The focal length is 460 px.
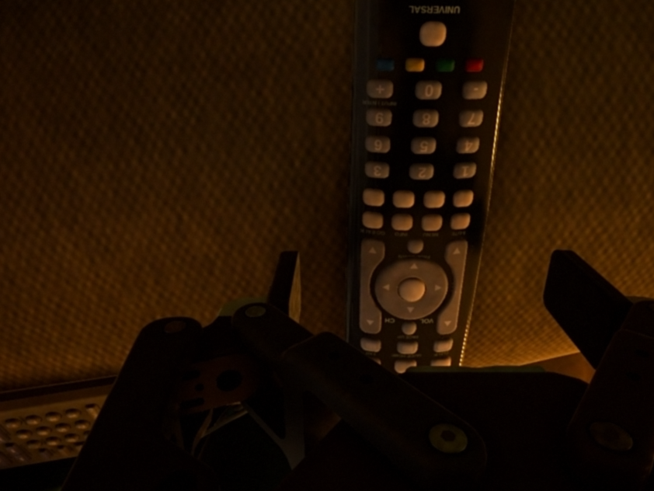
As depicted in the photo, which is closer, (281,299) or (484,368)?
(484,368)

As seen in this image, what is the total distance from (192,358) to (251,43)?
0.124 meters

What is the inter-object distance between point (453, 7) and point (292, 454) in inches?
4.72

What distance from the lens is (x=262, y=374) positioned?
11.4 cm

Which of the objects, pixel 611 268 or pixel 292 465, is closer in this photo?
pixel 292 465

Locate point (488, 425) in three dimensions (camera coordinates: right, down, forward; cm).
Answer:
(2.9, 3.2, 8.2)

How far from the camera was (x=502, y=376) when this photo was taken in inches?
3.69

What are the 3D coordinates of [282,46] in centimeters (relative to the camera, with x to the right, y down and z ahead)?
(-1.7, -7.5, 17.3)

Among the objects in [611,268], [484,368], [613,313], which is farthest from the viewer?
[611,268]

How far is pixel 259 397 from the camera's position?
0.386 feet

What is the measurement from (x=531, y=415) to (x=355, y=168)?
0.297 feet

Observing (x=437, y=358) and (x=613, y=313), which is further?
(x=437, y=358)

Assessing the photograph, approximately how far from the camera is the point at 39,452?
0.237 meters

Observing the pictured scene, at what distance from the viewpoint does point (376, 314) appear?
17.0cm

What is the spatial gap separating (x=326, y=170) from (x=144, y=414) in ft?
0.370

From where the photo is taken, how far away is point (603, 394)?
79 millimetres

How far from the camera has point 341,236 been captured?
182 millimetres

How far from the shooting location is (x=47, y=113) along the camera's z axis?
18.5 centimetres

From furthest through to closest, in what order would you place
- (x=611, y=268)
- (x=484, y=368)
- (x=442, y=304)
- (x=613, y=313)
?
(x=611, y=268), (x=442, y=304), (x=613, y=313), (x=484, y=368)

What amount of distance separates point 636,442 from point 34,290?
0.709 ft

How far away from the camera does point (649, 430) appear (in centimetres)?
7.1

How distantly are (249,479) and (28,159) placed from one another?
196 mm

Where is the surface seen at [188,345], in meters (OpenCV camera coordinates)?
(-0.030, 0.022, 0.103)
